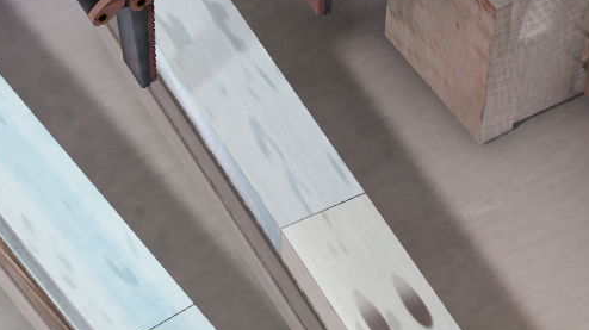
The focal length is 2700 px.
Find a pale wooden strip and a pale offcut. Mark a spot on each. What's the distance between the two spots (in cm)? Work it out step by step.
Pale wooden strip: pixel (231, 97), depth ≈ 123.7 cm
Pale offcut: pixel (370, 272), depth ≈ 117.3 cm
Difference across the image ≈ 9.5 cm
Depth difference = 123.7 - 117.3 = 6.4 cm
Total distance = sqrt(difference across the image^2 + depth difference^2) = sqrt(9.5^2 + 6.4^2) = 11.5 cm
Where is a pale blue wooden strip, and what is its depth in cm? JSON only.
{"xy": [87, 290], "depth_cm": 117.0}
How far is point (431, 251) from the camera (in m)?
1.25
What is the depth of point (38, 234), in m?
1.19
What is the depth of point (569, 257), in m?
1.25
